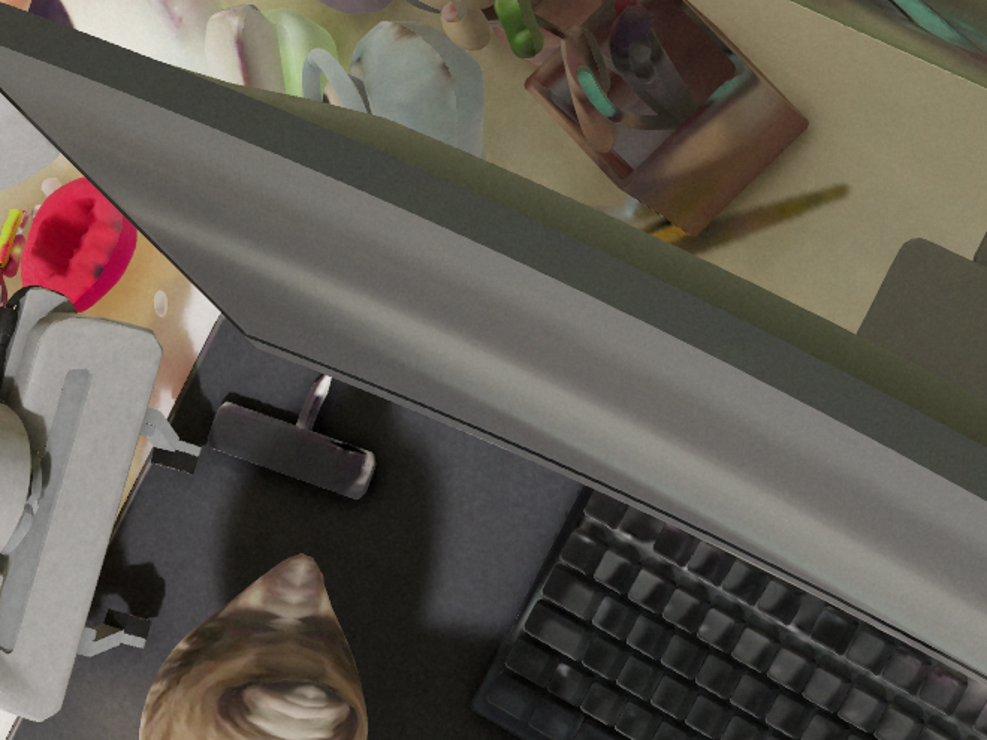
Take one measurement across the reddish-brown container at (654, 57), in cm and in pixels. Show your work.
Physical size ~ 8.2 cm
Opposite edges: (571, 138), (701, 13)
Size in pixels = sqrt((701 - 571)**2 + (138 - 13)**2) = 180 px
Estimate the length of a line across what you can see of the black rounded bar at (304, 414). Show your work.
Physical size ~ 4.8 cm
Opposite edges: (283, 473), (316, 382)
Size in pixels = sqrt((316 - 283)**2 + (473 - 382)**2) = 97 px
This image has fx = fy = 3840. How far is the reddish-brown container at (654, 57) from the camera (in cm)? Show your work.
Depth = focal length * physical size / size in pixels = 3840 * 8.2 / 180 = 174.9 cm
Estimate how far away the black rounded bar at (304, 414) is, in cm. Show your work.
Depth = focal length * physical size / size in pixels = 3840 * 4.8 / 97 = 190.0 cm
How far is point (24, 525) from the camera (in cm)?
184.0
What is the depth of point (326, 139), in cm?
136.6
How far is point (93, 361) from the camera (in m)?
1.866
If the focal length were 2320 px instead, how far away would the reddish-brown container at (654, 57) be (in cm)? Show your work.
Depth = focal length * physical size / size in pixels = 2320 * 8.2 / 180 = 105.7 cm
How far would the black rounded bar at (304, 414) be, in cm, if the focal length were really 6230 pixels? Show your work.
Depth = focal length * physical size / size in pixels = 6230 * 4.8 / 97 = 308.3 cm
